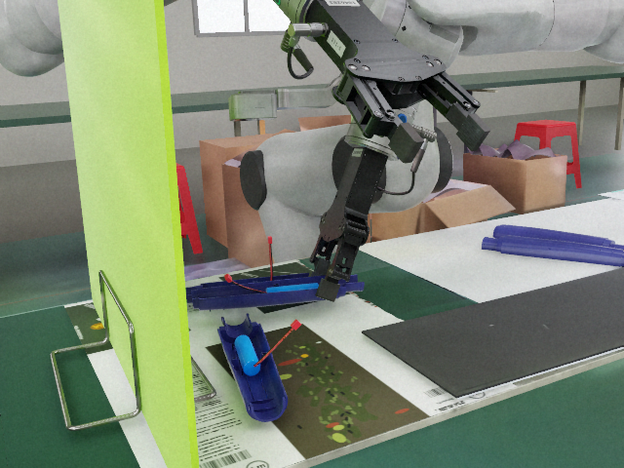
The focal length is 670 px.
From where this photo was taken, how far away is the blue shell at pixel 253,360 (centimetres)? Tell me briefly. 53.2 cm or so.
Next, the distance between the black sheet at pixel 531,318 and the surface at 94,351. [centimetres] Answer in a sentence. They're about 40.2 cm apart.
From this vantage point, how far off is the battery shell at pixel 205,301 (centimetres)? Tell me briefly. Somewhere near 62.6 cm.
Depth of the lime green board at pixel 130,141 from the viewer (centimetres)? Tell me briefly. Around 38.8 cm.
